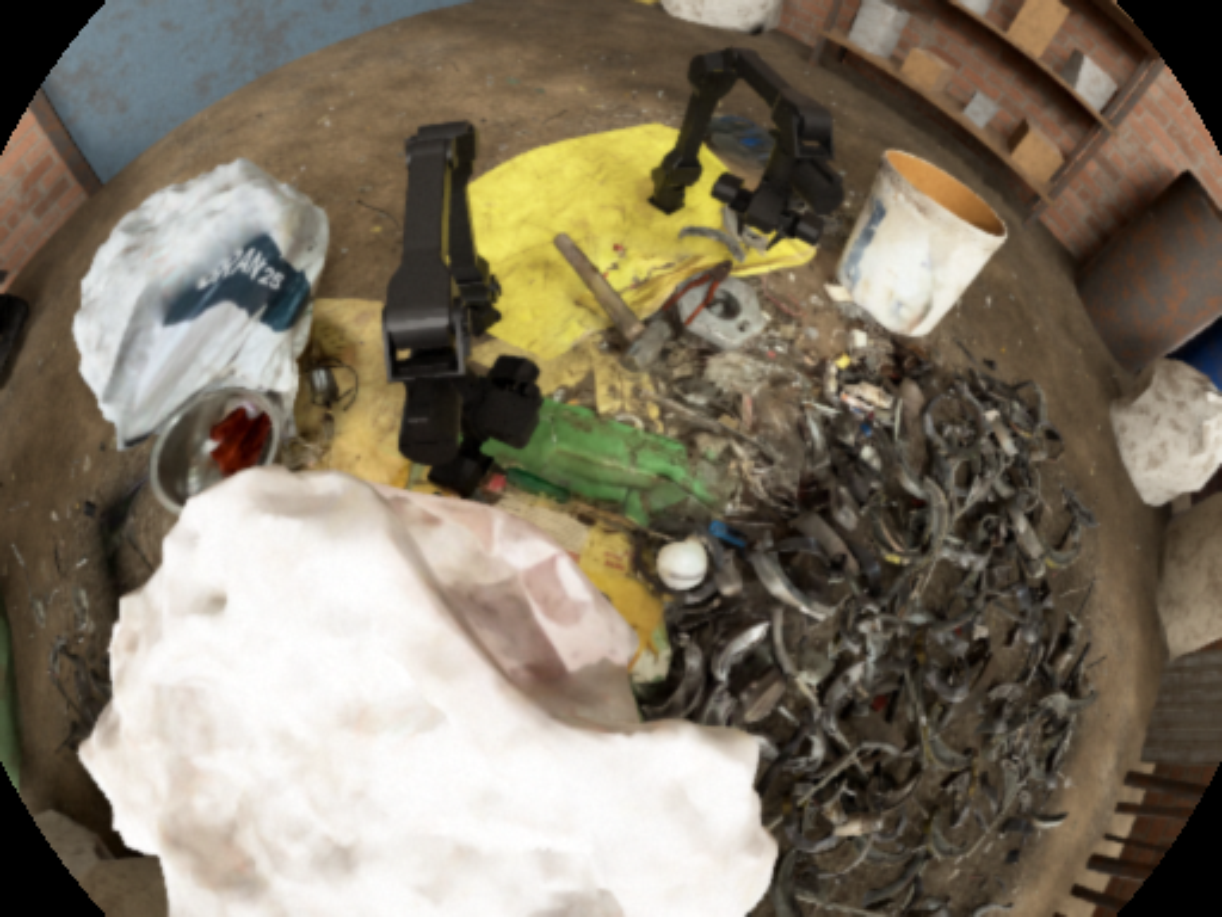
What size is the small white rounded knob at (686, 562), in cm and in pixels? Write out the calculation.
Actual size ≈ 7.2 cm
Opposite edges: (659, 574), (706, 555)
Size in pixels = √((706 − 659)² + (574 − 555)²) = 51 px
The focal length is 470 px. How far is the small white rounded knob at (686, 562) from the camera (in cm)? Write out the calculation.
Depth = focal length × actual size / size in pixels = 470 × 7.2 / 51 = 66.4 cm
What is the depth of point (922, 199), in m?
0.634
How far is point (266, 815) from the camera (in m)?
0.219
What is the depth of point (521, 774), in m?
0.221
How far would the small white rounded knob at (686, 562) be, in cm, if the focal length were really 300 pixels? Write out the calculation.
Depth = focal length × actual size / size in pixels = 300 × 7.2 / 51 = 42.4 cm
